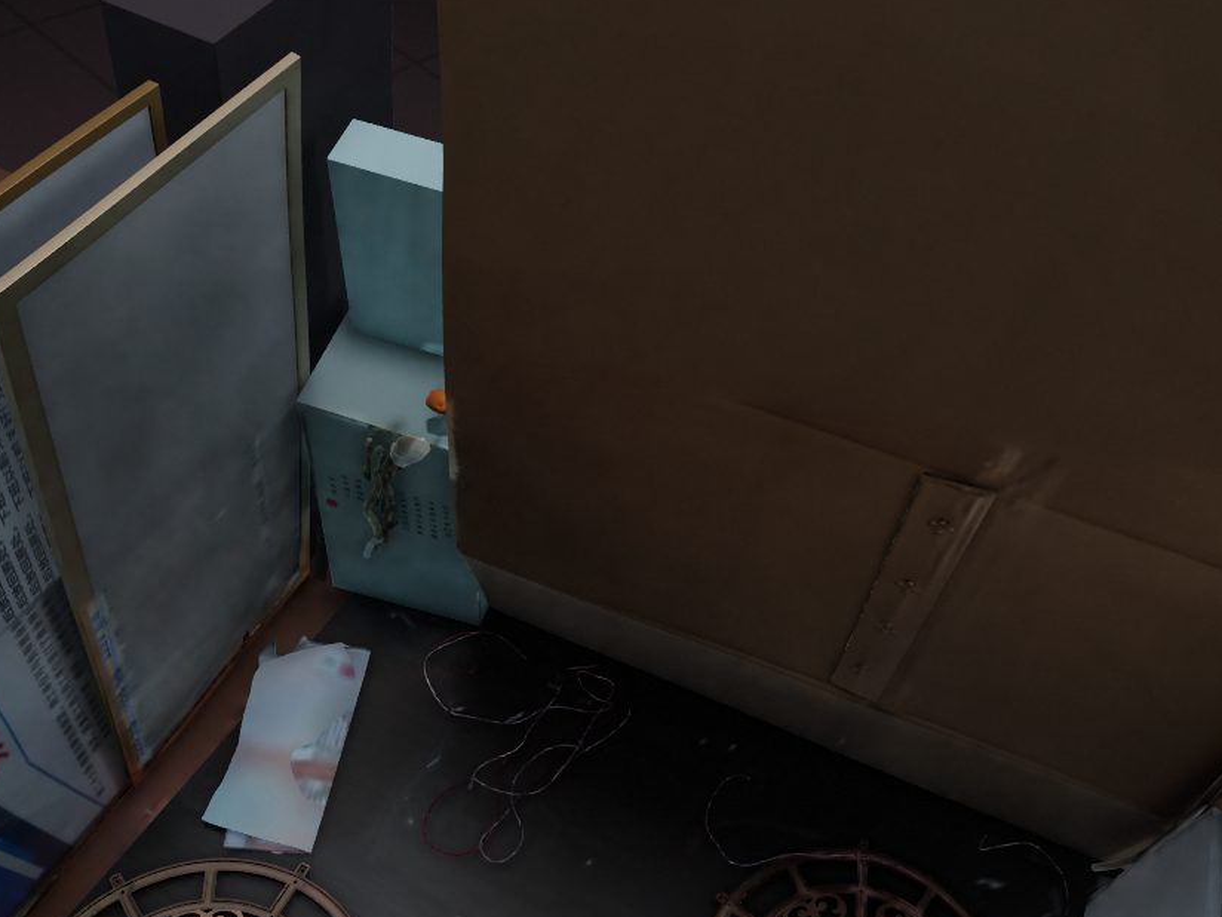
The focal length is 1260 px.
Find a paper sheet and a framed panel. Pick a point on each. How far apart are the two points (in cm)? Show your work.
Paper sheet: pixel (288, 754), depth ≈ 105.7 cm
Framed panel: pixel (212, 499), depth ≈ 92.5 cm
Difference across the image ≈ 21.6 cm
Depth difference = 105.7 - 92.5 = 13.2 cm
Straight-line distance = sqrt(difference across the image^2 + depth difference^2) = sqrt(21.6^2 + 13.2^2) = 25.3 cm
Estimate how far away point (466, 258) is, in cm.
75.5
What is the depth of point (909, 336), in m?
0.69
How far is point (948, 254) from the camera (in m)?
0.63
